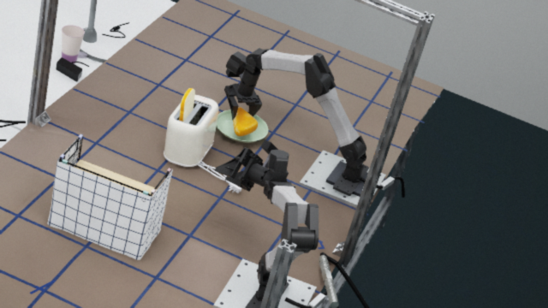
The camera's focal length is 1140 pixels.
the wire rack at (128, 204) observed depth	3.4 m
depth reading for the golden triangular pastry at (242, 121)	4.1 m
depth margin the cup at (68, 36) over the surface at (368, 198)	0.8 m
